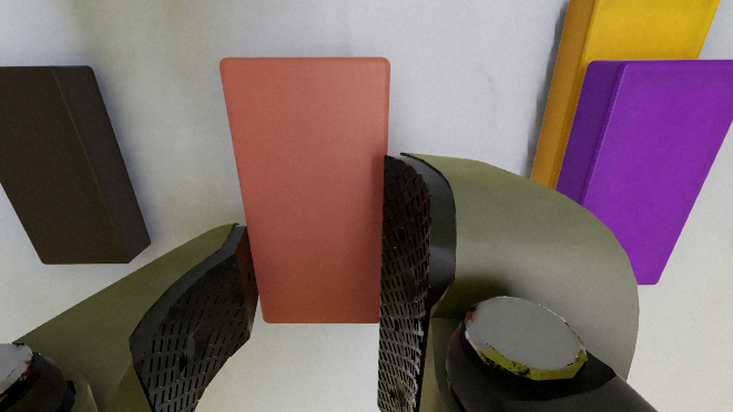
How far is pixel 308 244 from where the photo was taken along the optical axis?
6.8 centimetres

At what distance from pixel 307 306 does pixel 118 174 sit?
75 millimetres

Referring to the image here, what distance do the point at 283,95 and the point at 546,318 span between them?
1.99 inches

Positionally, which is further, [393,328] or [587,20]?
[587,20]

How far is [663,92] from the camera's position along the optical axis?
0.07m

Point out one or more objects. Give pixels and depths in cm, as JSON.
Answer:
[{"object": "salmon block", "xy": [288, 125], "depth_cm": 5.8}, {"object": "purple block", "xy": [653, 134], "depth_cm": 7.5}, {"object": "dark brown block", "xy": [65, 142], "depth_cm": 8.7}, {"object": "yellow-orange block", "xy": [662, 16], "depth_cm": 7.7}]

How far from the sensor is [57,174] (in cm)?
9.0

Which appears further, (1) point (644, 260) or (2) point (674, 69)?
(1) point (644, 260)

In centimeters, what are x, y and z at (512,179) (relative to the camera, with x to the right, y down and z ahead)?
(1.7, -0.3, 3.9)

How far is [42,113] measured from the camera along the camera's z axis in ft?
0.27

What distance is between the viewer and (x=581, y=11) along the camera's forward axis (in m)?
0.08

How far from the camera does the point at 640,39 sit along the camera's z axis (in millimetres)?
79

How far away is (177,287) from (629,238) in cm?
10.6

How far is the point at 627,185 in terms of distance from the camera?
0.08m

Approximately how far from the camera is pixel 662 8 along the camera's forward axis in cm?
7.6

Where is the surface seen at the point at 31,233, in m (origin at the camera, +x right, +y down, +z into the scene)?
(-0.104, 0.008, 0.098)

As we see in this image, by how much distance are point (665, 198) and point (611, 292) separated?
74mm

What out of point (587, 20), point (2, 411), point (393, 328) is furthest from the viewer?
point (587, 20)
